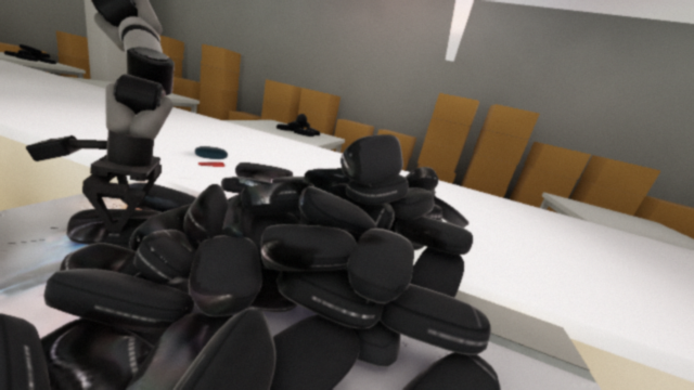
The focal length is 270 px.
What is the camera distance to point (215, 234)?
1.274 ft

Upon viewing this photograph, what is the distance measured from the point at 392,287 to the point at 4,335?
1.081ft

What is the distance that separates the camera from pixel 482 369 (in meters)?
0.316

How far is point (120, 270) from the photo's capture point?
1.119 ft

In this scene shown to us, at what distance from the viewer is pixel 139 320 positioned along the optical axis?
27.5cm

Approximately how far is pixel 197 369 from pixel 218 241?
8.41 inches

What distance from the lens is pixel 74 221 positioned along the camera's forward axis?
0.413 m

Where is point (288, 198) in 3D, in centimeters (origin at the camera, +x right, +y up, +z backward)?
(-9.1, -0.6, -43.1)

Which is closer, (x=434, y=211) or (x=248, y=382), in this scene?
(x=248, y=382)

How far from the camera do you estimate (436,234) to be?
0.502 m

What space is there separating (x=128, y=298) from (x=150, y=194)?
328 millimetres

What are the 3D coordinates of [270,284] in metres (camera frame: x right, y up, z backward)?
(-0.104, -0.121, -0.372)

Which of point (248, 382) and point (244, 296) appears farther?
point (244, 296)

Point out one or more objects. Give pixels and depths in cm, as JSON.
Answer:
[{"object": "black pouch", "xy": [329, 211], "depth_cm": 38.1}, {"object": "black case", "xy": [74, 294], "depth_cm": 26.3}]

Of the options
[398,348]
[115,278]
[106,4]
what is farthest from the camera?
[106,4]

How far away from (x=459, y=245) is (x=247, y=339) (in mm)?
386

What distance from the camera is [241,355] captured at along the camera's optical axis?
20.5 cm

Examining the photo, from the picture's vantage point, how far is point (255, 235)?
1.346 ft
